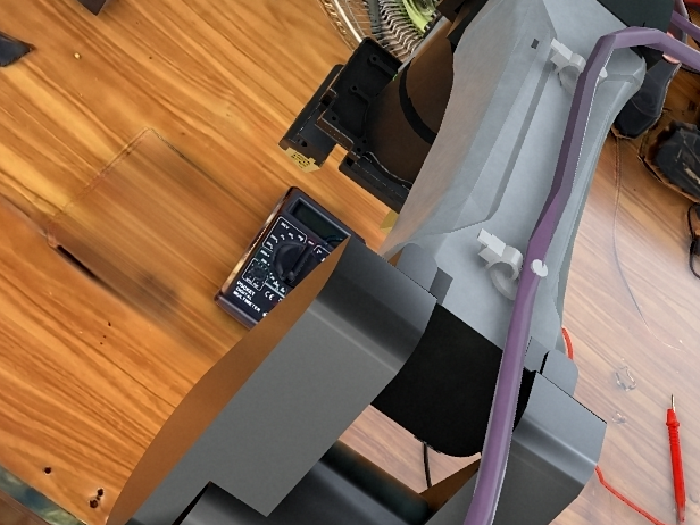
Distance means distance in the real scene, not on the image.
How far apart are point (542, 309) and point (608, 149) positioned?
851mm

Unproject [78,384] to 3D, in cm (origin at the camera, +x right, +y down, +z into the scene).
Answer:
(-18.3, 8.2, 75.1)

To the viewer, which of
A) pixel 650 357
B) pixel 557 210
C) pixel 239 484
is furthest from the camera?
pixel 650 357

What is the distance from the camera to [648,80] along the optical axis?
44.69 inches

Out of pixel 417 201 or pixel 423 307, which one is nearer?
pixel 423 307

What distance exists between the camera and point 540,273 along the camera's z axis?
1.017 feet

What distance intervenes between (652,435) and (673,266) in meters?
0.20

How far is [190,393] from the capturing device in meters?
0.36

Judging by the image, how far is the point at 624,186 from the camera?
1.12 meters

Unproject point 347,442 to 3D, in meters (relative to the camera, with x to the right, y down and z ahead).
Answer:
(-0.002, 0.136, 0.834)

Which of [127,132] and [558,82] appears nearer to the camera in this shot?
[558,82]

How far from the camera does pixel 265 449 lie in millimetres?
296

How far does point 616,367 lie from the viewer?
1.00 metres

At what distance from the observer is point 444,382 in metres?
0.32

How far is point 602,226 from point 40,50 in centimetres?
54.8

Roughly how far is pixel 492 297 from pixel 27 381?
0.50 meters

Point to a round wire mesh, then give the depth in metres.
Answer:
(393, 32), 1.050 metres

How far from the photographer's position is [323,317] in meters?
0.28
